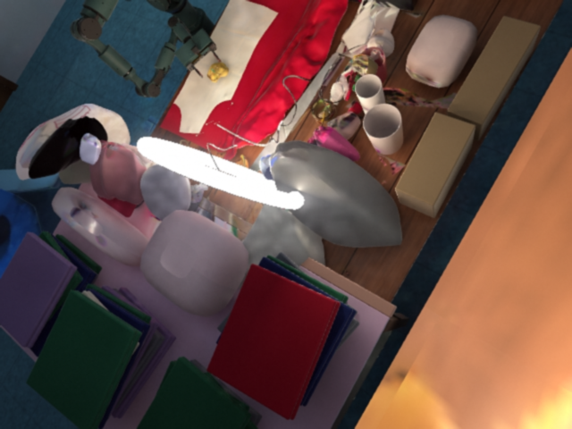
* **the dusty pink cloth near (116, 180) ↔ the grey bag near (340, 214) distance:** 76 cm
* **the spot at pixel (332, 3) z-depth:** 157 cm
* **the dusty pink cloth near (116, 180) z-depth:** 141 cm
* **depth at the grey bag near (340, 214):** 127 cm
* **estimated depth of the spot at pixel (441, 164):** 119 cm
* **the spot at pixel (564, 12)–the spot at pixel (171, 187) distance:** 216 cm
